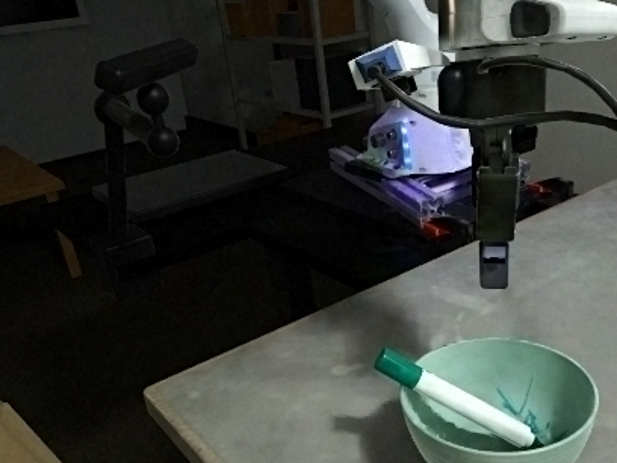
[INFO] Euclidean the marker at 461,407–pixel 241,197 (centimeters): 89.5
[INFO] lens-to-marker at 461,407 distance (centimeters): 50.0
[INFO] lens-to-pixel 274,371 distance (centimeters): 69.0
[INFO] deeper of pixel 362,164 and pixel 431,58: pixel 362,164
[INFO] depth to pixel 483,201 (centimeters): 46.3
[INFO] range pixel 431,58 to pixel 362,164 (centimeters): 71.8
